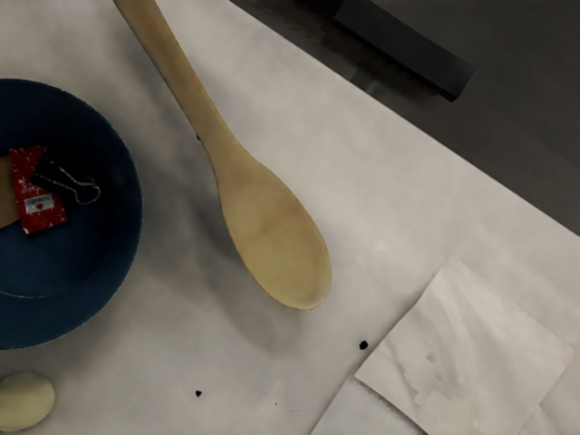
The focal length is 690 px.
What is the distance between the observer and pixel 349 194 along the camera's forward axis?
529 millimetres

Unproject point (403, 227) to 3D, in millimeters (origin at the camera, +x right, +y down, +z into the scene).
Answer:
(87, 8, 530)

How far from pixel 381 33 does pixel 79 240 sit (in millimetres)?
964

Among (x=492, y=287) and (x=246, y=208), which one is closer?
(x=246, y=208)

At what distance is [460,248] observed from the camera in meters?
0.53

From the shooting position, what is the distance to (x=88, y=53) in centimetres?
52.1

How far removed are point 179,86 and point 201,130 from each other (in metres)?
0.03

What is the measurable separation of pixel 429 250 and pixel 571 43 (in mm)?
1125

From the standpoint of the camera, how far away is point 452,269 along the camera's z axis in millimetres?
529

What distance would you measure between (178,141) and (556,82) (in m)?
1.16

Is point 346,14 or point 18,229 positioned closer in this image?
point 18,229

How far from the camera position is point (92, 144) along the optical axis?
48.8 centimetres

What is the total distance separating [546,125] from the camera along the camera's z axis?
1.45 metres

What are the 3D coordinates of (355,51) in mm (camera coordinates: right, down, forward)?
(136, -343, 1424)

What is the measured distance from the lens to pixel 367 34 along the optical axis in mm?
1329

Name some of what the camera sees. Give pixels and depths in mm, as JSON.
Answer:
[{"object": "ketchup sachet", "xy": [38, 207], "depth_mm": 502}, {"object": "wooden spoon", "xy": [269, 258], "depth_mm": 463}, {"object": "binder clip", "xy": [62, 162], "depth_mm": 503}]

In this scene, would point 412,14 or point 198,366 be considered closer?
point 198,366

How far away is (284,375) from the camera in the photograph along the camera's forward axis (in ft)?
1.69
